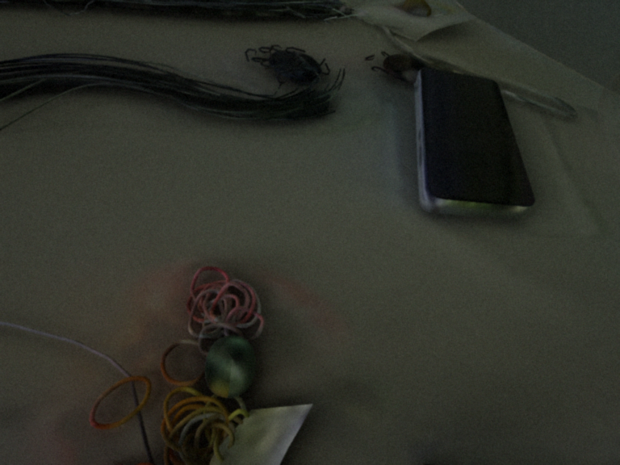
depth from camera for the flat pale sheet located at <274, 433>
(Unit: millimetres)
122mm

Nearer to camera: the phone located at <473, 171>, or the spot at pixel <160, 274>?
The spot at pixel <160, 274>

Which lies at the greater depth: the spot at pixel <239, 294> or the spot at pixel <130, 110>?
The spot at pixel <130, 110>

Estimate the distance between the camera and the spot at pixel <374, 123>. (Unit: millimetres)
274mm

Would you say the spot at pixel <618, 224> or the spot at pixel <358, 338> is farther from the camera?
The spot at pixel <618, 224>

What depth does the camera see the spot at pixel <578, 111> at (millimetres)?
361mm

